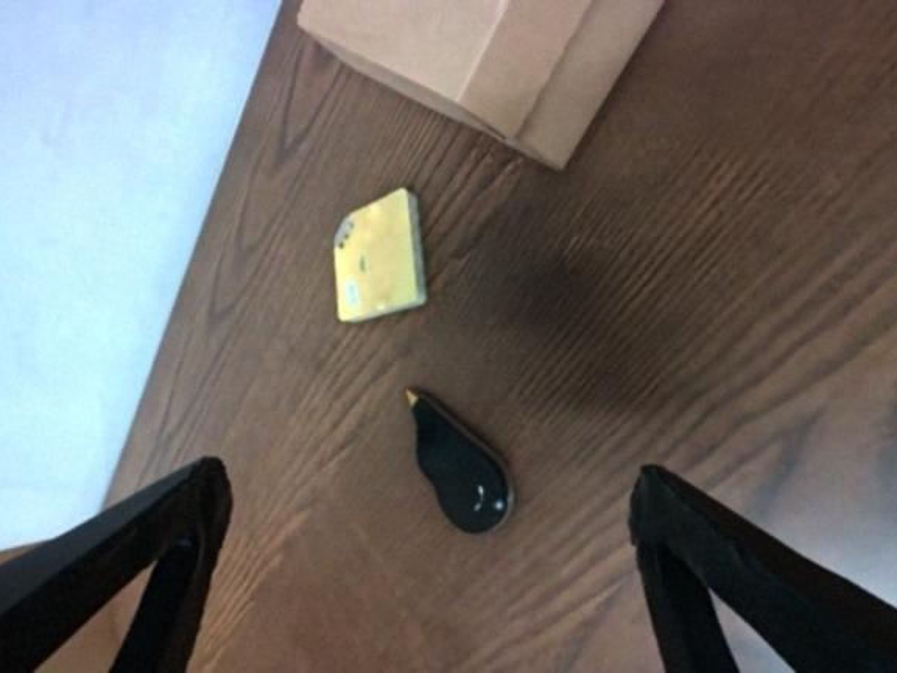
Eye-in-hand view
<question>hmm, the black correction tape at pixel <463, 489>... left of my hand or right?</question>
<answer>Right for the black correction tape at pixel <463, 489>.</answer>
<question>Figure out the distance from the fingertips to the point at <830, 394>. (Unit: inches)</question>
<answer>7.0 in.</answer>
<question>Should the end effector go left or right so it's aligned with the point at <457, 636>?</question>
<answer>Right for the point at <457, 636>.</answer>
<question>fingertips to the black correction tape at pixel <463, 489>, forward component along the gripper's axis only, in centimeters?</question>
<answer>Looks like 12.7 cm.</answer>
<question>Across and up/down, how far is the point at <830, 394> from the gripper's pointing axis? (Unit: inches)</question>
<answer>Go 6.1 in right and 1.3 in down.</answer>
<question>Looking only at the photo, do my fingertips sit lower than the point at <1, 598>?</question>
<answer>No.</answer>
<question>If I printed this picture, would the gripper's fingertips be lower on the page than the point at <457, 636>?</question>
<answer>No.</answer>
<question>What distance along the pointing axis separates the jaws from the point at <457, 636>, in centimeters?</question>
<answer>The point at <457, 636>: 9.6 cm.</answer>
